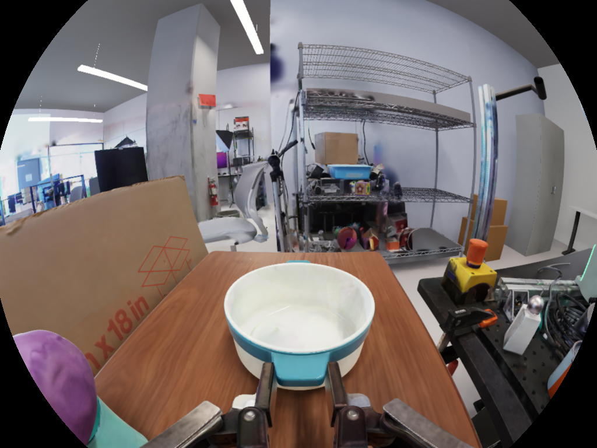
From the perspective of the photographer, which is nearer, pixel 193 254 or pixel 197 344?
pixel 197 344

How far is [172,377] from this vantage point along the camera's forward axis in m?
0.13

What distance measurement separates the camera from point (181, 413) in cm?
10.1

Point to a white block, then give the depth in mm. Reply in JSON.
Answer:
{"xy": [515, 324], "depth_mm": 142}

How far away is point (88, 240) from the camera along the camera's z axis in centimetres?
16.2

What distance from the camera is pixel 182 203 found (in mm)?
389

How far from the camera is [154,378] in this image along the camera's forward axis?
0.414ft

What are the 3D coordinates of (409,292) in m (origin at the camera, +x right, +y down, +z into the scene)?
(0.849, 0.523, 1.409)

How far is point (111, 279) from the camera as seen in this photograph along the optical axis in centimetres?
18.8

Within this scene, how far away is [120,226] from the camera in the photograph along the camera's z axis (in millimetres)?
220

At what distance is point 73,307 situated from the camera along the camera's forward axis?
11.9 centimetres

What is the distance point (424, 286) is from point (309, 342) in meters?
0.27

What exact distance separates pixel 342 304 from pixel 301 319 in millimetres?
47

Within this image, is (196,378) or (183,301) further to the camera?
(183,301)

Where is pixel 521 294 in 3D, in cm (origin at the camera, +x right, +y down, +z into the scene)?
(35.4, 11.2, 18.7)

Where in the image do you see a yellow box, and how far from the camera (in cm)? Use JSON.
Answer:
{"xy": [460, 274], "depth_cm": 27.9}

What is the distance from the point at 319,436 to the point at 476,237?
462 millimetres

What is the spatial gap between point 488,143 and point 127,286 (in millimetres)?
668
